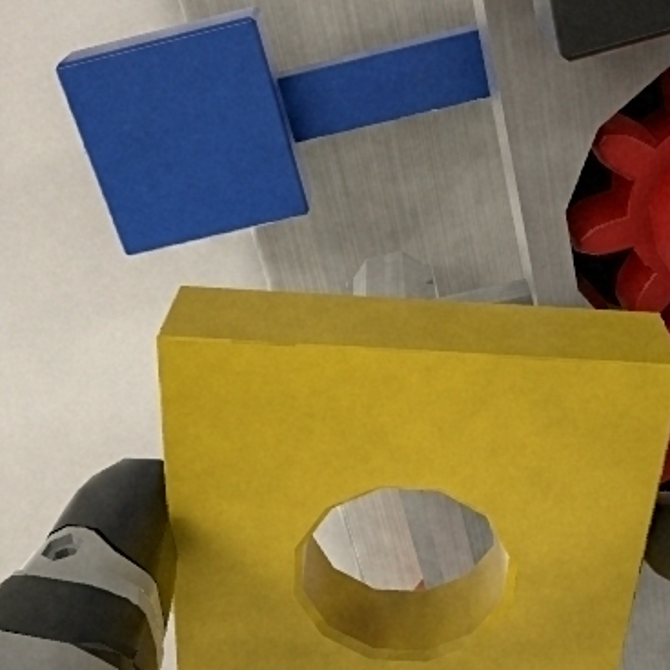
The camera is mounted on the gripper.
The straight-line distance between the surface at <31, 417> and the yellow rectangular plate at <319, 410> is 190 millimeters.
The surface at <559, 663> has a depth from the camera of 136 millimeters.
From where the picture was taken, the yellow rectangular plate at <319, 410> is about 121 millimeters away.
From where the picture was taken, the surface at <239, 31> is about 188 millimeters away.
